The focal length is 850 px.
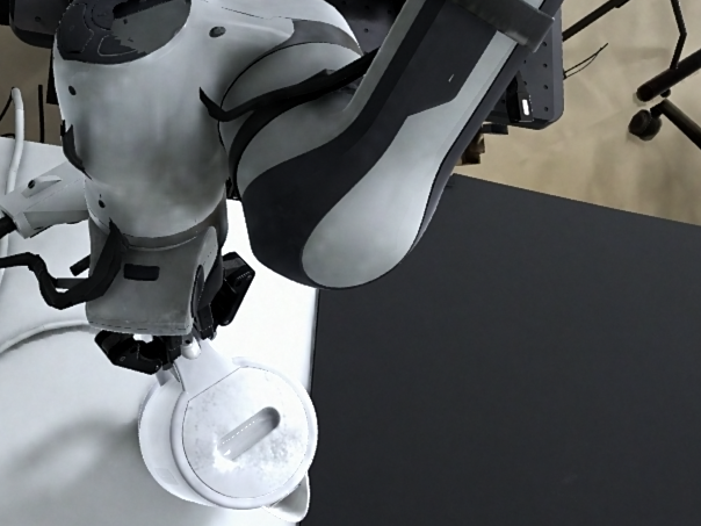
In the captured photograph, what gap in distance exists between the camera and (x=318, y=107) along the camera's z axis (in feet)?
1.42

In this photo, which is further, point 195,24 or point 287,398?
point 287,398

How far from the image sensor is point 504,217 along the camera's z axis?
3.444ft

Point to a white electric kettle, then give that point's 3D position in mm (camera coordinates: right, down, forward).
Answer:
(204, 419), at (-115, 123, 656)

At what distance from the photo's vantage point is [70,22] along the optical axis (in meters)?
0.43

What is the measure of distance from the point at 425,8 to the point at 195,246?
21.5cm

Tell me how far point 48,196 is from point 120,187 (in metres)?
0.13

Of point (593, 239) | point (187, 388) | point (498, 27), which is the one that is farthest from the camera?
point (593, 239)

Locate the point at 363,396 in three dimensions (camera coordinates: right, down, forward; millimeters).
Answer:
(14, 147, 929)

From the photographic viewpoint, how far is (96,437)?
824mm

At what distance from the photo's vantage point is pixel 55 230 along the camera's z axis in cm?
85.2

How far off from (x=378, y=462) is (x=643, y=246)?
465mm

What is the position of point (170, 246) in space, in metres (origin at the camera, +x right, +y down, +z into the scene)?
(-0.110, -0.010, 0.512)

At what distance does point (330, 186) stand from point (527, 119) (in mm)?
660

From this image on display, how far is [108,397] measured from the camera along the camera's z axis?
2.745 feet

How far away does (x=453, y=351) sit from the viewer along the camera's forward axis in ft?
3.23

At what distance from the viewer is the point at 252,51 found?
457 mm

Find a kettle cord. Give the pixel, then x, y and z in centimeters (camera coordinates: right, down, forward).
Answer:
[41, 328], at (-30.3, 6.4, 81.3)

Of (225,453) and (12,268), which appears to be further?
(12,268)
